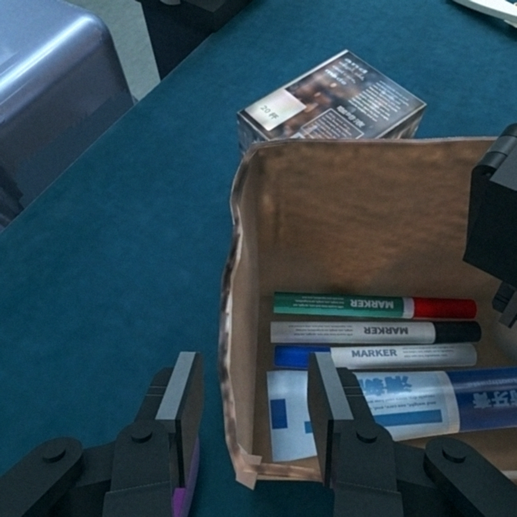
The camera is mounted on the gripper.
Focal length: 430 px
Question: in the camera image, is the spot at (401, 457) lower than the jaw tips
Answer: yes

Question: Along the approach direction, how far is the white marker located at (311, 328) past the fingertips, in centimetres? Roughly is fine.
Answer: 14 cm

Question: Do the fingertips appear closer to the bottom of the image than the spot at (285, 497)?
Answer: no

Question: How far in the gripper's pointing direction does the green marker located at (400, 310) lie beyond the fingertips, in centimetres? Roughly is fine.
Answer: 15 cm

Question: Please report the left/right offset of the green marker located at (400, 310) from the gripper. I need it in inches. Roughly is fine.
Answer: right by 4 in

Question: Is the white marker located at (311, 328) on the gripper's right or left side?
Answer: right

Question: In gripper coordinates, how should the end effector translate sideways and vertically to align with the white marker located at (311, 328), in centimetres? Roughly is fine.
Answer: right by 4 cm, down by 5 cm

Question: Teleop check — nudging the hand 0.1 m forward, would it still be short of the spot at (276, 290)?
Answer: yes

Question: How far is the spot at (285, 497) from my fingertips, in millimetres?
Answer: 160 mm

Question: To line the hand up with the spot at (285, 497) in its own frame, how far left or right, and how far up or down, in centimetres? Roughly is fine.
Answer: right by 2 cm, down by 14 cm

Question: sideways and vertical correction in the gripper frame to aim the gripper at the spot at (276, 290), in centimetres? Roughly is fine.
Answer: right by 1 cm, down by 3 cm

